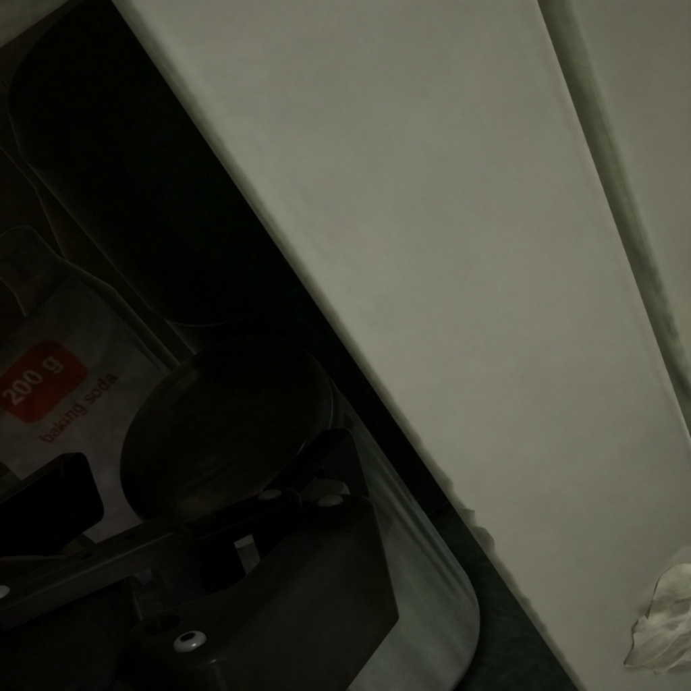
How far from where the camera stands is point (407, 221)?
14.2 centimetres

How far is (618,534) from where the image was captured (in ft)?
0.674

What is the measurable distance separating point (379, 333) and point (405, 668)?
209 mm

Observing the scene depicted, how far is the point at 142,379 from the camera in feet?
1.259

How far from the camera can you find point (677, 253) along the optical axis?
168mm

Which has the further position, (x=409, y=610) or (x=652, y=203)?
(x=409, y=610)

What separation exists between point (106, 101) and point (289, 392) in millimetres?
91

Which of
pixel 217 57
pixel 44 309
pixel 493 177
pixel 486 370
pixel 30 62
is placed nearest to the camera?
pixel 217 57

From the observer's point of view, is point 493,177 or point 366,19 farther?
point 493,177

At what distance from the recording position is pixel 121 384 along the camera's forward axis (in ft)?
1.253

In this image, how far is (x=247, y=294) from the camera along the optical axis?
0.308 meters

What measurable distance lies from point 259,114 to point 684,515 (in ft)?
0.443

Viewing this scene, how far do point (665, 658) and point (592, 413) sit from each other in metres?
0.090

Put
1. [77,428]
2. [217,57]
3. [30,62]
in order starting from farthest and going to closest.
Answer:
[77,428] > [30,62] > [217,57]

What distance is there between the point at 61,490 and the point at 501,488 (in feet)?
0.489

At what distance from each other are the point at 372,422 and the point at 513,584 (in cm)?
16.1

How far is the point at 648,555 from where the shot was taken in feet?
0.703

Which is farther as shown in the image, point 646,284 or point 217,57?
point 646,284

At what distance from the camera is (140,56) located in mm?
273

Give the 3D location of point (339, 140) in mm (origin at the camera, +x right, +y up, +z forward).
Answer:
(-1, 26, 131)

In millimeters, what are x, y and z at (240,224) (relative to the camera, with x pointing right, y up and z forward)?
(-30, 35, 291)

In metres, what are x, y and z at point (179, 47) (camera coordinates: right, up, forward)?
(-0.019, 0.034, 0.116)

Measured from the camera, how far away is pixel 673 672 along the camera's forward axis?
0.247m
